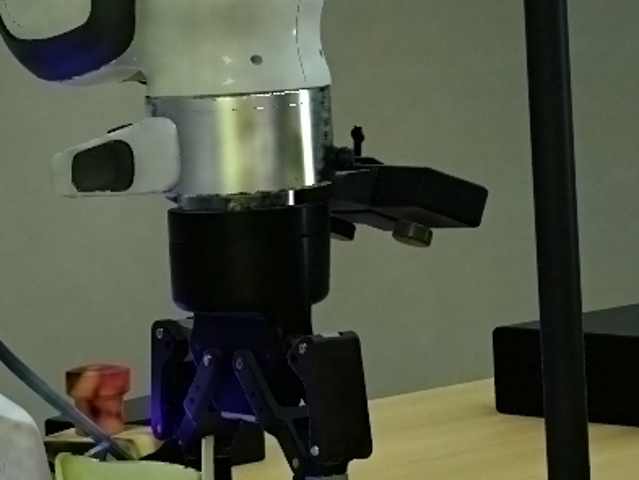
> What's the front-to-back distance from pixel (101, 64) to pixel (65, 345), relative to the camera in m?
1.6 meters
> What's the additional depth of pixel (91, 264) compared with pixel (555, 428) in m?
1.5 meters
> Could you estimate how far pixel (210, 168) is from the camera in m?
1.5 meters
